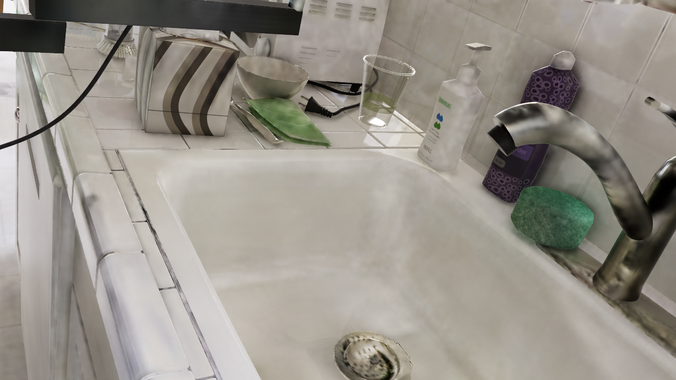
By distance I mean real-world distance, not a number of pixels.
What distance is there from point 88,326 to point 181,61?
13.95 inches

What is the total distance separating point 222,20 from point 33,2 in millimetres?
154

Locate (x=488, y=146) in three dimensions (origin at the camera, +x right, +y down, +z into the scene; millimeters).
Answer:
(249, -71, 964)

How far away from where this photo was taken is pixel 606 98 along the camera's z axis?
30.79 inches

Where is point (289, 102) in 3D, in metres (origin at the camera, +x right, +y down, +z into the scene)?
(-0.081, -0.147, 0.980)

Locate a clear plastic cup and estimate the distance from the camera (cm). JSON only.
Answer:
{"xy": [382, 77], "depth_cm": 98.1}

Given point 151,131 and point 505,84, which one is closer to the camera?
point 151,131

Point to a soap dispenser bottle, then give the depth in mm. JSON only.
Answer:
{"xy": [448, 141], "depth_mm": 909}

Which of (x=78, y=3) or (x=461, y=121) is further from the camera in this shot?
(x=461, y=121)

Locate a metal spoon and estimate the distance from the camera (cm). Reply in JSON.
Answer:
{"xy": [255, 122], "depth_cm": 89.8}

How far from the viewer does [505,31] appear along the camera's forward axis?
3.027 feet

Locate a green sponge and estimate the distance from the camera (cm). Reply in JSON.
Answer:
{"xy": [556, 228], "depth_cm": 76.1}

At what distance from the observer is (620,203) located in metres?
0.626

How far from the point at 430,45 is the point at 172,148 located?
53.3 centimetres

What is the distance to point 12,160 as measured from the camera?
7.697ft

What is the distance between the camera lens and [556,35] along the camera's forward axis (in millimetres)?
844

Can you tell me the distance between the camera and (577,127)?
55.2cm

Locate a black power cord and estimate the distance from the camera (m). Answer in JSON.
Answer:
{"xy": [309, 107], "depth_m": 1.017}

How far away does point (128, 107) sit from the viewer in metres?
0.856

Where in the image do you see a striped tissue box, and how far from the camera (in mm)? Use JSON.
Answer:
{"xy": [185, 101], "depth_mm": 797}

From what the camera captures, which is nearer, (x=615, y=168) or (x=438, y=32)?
(x=615, y=168)

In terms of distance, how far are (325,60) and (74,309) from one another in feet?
2.016

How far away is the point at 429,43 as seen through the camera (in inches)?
42.35
